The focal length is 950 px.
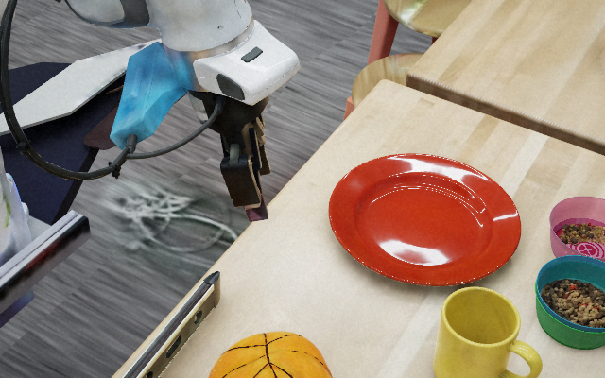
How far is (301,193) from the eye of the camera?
4.380 ft

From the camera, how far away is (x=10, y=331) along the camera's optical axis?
2.330m

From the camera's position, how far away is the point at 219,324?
1.150 metres

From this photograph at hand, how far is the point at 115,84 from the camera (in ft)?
5.371

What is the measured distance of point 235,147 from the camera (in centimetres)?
91.8

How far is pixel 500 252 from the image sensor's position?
123.0 cm

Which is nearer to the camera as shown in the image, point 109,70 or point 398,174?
point 398,174

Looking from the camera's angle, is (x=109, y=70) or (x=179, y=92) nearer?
(x=179, y=92)

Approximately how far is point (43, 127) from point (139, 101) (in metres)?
0.716

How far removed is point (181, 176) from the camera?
109.03 inches

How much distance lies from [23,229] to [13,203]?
1.72 inches

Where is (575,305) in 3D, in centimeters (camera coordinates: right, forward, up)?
(33.5, 116.0, -14.3)

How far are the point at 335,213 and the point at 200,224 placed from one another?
1397mm

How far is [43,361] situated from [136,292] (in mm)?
297

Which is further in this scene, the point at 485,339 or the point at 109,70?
the point at 109,70

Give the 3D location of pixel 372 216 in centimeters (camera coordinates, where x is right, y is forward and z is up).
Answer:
(9.7, 129.8, -3.8)

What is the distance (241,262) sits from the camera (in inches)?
48.42
